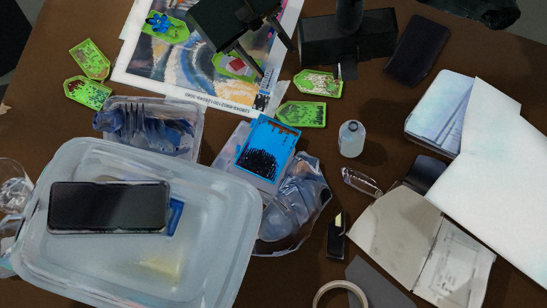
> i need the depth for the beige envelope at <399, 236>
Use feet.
The camera is 4.7 ft from the beige envelope at <399, 236>.
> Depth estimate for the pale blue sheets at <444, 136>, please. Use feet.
About 4.9 ft.
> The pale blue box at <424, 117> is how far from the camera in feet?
4.9 ft.
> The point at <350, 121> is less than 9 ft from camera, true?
Yes
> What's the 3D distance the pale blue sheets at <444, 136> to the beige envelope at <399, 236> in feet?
Roughly 0.7 ft.
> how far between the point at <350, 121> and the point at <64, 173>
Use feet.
I'd say 1.6 ft.
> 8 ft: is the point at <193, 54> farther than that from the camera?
No
